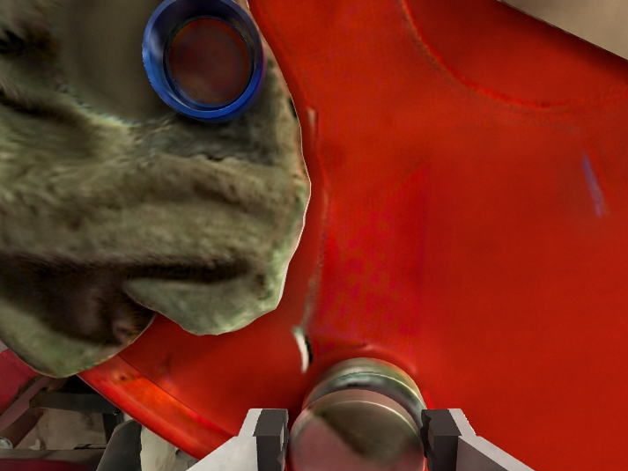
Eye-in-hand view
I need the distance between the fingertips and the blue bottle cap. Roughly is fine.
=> The fingertips are 0.15 m from the blue bottle cap.
